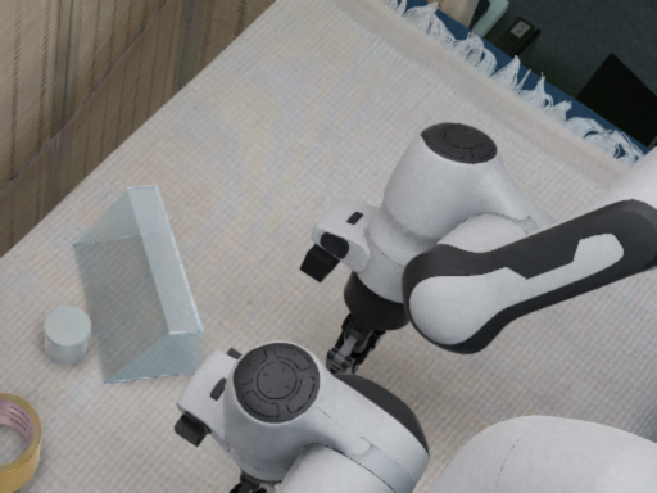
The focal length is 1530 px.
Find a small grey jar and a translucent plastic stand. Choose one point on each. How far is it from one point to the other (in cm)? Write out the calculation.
Small grey jar: at (59, 354), depth ≈ 167.1 cm
Translucent plastic stand: at (164, 320), depth ≈ 163.0 cm
Gap across the image ≈ 12.6 cm
Depth gap = 167.1 - 163.0 = 4.1 cm
Total distance = √(gap across the image² + depth gap²) = √(12.6² + 4.1²) = 13.3 cm
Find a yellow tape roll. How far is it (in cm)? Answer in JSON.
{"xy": [31, 425], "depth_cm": 159.2}
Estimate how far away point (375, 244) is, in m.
1.448
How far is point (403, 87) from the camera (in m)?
2.009
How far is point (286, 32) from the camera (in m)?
2.023
